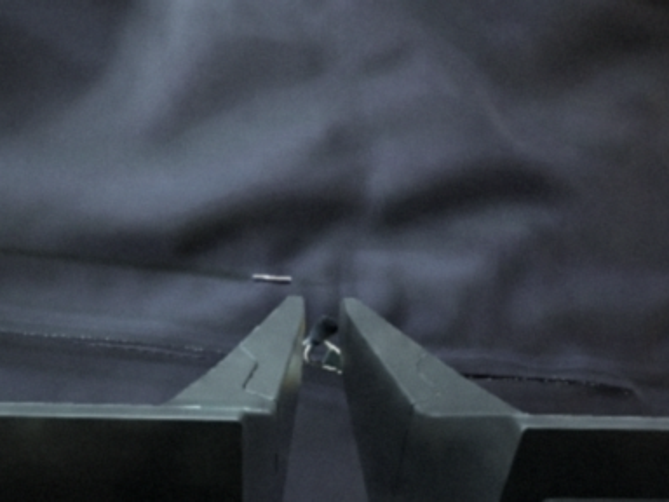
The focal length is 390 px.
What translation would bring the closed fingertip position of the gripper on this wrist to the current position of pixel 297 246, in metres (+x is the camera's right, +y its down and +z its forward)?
(-0.008, -0.019, 0.030)

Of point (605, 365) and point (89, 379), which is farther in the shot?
point (605, 365)

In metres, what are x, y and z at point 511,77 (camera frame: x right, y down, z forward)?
(0.067, -0.066, 0.153)

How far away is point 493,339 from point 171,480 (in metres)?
0.125

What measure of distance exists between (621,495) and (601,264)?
13.5 cm

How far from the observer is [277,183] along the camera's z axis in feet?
0.427

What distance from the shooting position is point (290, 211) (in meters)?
0.134

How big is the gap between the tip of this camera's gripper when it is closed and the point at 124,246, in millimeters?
68

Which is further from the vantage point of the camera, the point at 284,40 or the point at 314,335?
the point at 284,40

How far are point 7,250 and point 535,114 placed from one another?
0.628 feet

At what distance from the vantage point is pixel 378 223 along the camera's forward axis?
5.63 inches

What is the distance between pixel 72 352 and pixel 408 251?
117 millimetres

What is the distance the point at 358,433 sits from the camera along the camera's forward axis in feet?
0.284

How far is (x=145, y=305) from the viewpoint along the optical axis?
12.6cm

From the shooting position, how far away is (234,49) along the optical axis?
0.453 ft

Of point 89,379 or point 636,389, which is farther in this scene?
point 636,389

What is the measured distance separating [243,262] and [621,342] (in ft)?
0.454

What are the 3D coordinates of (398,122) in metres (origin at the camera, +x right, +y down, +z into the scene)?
(0.022, -0.046, 0.141)

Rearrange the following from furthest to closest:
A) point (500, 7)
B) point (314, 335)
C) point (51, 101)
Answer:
point (500, 7) > point (51, 101) > point (314, 335)

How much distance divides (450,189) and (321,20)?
0.079 metres

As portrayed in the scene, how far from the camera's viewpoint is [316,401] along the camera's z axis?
123mm

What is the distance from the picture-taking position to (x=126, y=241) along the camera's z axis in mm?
123

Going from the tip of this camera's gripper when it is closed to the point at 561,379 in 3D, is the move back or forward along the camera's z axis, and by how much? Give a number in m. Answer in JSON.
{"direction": "forward", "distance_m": 0.028}

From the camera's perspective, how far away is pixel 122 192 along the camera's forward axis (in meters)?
0.124

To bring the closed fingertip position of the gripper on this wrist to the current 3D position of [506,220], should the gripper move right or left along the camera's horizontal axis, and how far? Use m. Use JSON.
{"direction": "right", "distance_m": 0.067}

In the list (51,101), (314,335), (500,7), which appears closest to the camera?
(314,335)

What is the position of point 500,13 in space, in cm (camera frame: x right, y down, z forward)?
(6.3, -9.1, 15.4)
